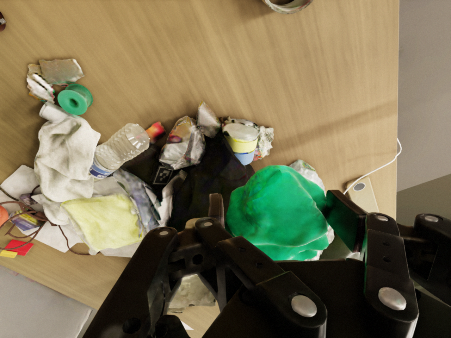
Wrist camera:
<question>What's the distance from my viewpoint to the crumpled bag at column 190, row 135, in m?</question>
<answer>0.463</answer>
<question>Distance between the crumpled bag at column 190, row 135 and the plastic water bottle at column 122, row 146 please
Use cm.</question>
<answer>12.6</answer>
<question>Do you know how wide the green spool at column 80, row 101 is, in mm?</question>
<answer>54</answer>
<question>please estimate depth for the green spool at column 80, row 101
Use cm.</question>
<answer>42.6</answer>
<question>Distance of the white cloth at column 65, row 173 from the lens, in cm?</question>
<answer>46.8</answer>
